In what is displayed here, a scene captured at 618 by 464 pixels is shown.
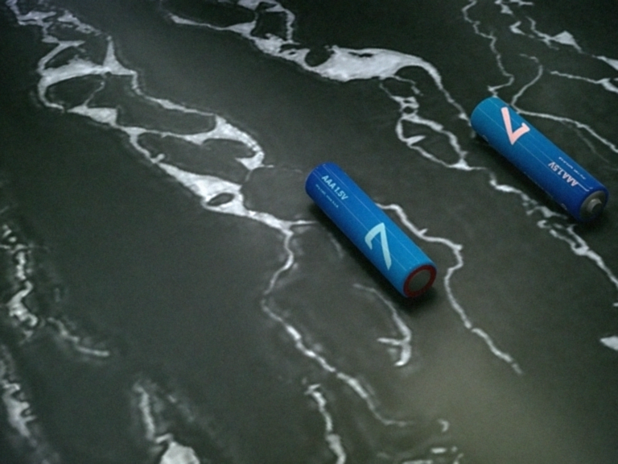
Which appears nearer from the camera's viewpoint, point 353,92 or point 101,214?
point 101,214

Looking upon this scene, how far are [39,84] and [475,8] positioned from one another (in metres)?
0.124

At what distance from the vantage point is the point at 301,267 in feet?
1.277

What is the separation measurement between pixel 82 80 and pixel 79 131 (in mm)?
22

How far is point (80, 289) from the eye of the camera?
0.387m

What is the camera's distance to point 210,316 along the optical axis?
37.9 cm

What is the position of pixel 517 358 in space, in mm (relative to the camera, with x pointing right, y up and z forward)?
(46, -28, 365)

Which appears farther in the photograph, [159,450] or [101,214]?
[101,214]

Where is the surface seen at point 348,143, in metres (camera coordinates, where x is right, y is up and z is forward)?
(0.010, 0.023, 0.422)

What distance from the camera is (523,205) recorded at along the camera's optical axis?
0.402 metres

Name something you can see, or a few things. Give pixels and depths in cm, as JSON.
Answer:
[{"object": "blue battery", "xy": [558, 180], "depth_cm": 39.5}]

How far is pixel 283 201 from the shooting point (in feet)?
1.334

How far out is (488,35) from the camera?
1.486ft

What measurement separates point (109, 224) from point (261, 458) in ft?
0.278

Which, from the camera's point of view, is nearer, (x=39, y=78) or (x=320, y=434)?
(x=320, y=434)

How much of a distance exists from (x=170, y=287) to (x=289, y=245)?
0.031m

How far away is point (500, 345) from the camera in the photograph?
1.208ft

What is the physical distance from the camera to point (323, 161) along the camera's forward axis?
1.368 feet
